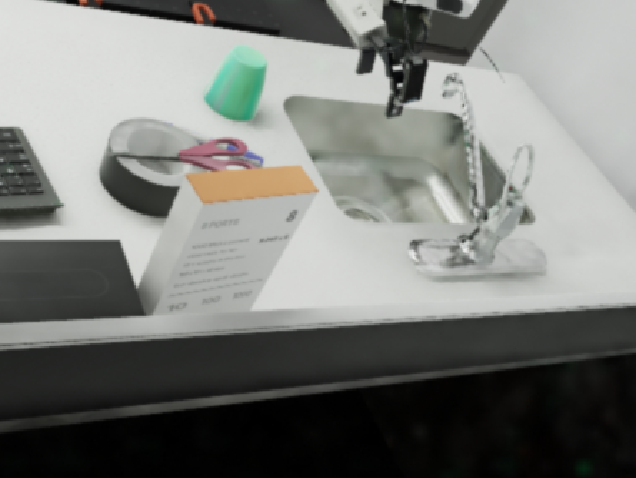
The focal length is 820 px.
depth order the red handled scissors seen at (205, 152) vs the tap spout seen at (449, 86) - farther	the tap spout
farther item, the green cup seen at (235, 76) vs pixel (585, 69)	pixel (585, 69)
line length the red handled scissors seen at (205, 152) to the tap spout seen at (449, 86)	0.41 m
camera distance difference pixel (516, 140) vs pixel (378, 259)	0.40 m
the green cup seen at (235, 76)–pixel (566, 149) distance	0.70 m
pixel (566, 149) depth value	1.50 m
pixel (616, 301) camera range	1.02 m
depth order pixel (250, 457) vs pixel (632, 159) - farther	pixel (250, 457)
